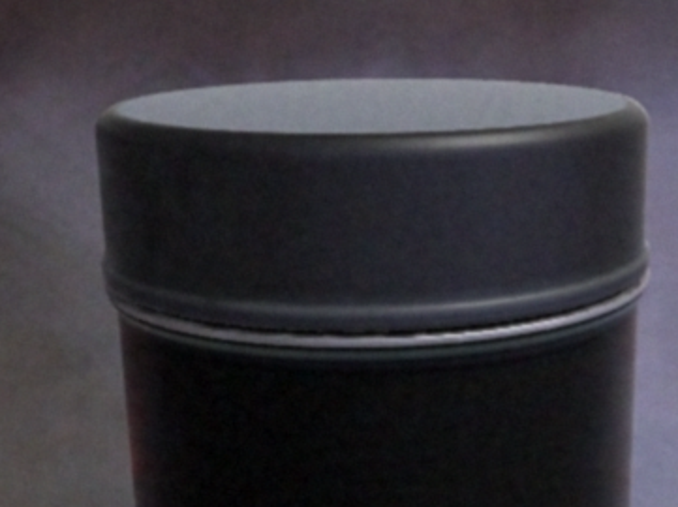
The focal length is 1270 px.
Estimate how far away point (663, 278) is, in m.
0.396
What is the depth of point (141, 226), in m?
0.166
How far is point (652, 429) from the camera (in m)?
0.413
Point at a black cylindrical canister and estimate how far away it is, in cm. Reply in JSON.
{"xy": [496, 201], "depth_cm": 15.7}
